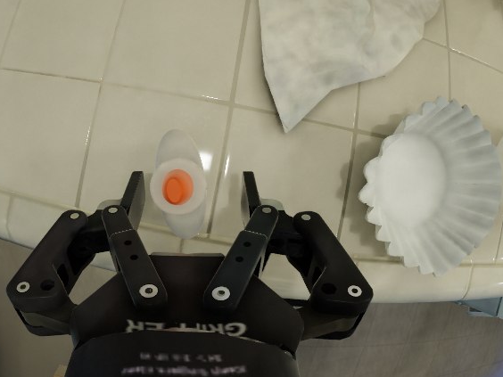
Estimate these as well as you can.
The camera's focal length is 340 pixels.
> Report fingertip-to-white crumpled paper sheet @ <368, 11> range.
Options: 223 mm | 1039 mm | 482 mm
223 mm
> Give me the side offset to point <384, 67>, measured from the fingertips.
Options: left: 175 mm | right: 175 mm
right: 175 mm
> Please report the distance between the lens and point <384, 67>.
Options: 276 mm | 171 mm
276 mm
